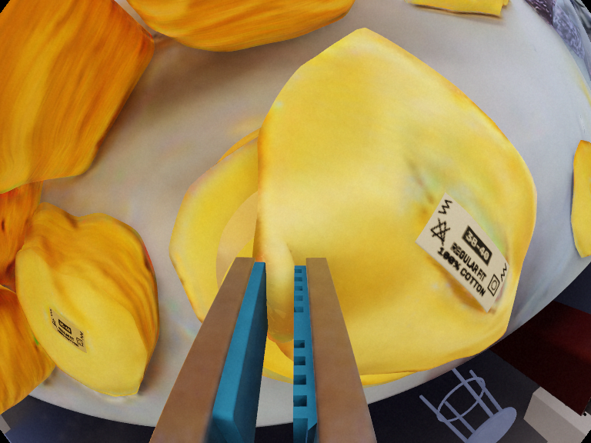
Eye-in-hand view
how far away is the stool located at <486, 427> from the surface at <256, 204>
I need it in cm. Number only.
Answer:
121.5
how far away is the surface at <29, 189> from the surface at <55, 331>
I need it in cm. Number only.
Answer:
16.0
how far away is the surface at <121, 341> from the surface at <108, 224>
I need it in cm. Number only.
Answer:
10.3
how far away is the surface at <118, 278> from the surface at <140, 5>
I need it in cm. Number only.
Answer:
20.0
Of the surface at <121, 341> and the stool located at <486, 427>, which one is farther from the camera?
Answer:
stool located at <486, 427>
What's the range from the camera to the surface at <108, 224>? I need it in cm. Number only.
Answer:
18.0
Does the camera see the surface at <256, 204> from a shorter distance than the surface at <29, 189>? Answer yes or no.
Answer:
yes
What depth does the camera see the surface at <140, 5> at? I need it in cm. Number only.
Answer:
9.4
